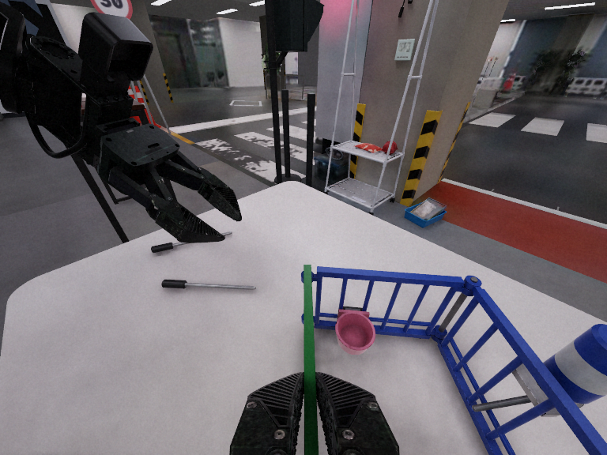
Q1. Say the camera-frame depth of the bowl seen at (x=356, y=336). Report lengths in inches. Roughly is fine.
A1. 10 inches

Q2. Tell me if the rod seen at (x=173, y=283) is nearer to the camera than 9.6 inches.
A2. no

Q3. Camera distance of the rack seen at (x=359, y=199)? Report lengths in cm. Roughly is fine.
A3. 205 centimetres

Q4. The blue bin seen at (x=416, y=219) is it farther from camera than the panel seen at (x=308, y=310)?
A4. yes

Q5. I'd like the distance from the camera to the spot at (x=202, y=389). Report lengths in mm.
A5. 247 millimetres

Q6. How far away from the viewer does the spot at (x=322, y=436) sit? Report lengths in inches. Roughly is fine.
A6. 9 inches

